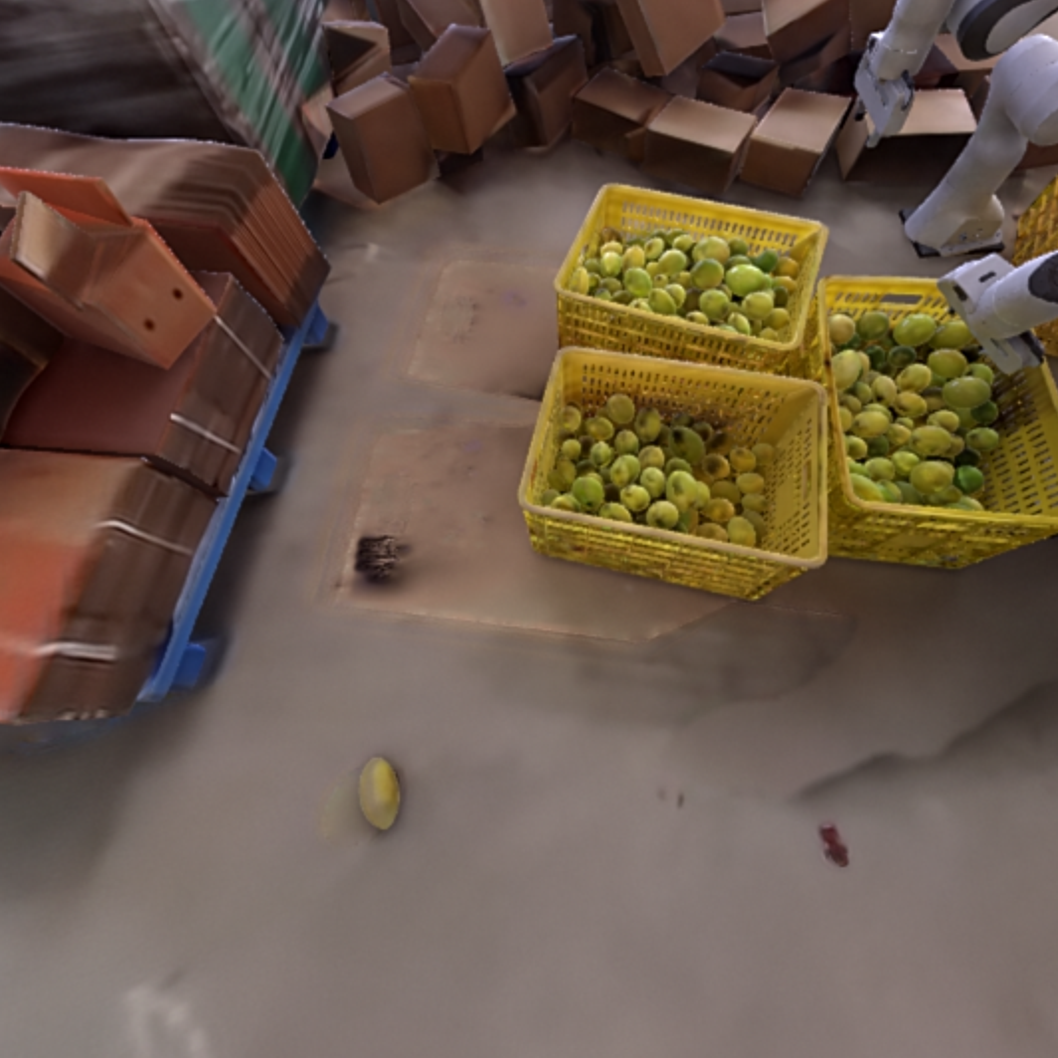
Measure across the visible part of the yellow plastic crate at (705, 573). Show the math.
Actual size ≈ 48.7 cm
Edges: (529, 452), (827, 497)
Size in pixels = sqrt((827 - 529)^2 + (497 - 452)^2) = 301 px
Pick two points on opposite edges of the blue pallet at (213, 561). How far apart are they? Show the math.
Actual size ≈ 84.8 cm
Edges: (163, 697), (299, 330)
Size in pixels = sqrt((299 - 163)^2 + (697 - 330)^2) = 391 px
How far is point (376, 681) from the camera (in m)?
1.000
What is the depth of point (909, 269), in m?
1.313
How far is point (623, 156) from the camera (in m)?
1.595
